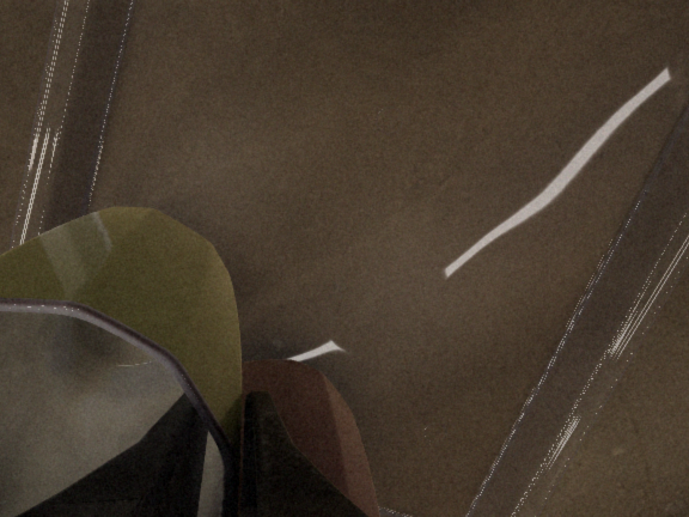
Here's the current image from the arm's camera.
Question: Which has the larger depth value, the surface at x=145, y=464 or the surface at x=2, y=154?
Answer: surface at x=2, y=154

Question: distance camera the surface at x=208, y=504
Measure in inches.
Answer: 5.5

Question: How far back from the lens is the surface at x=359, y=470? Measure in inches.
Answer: 8.1

